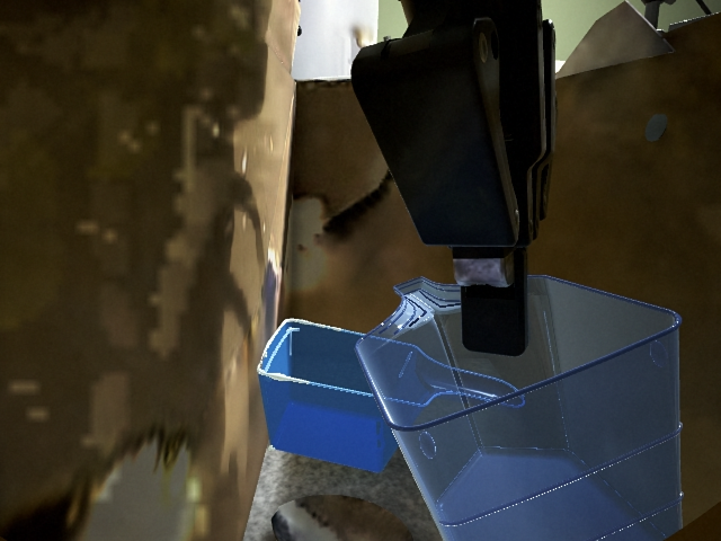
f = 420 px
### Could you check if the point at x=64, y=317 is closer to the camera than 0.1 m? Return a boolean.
true

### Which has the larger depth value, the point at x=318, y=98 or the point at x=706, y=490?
point at x=318, y=98

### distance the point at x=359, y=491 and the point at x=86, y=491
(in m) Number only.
0.145

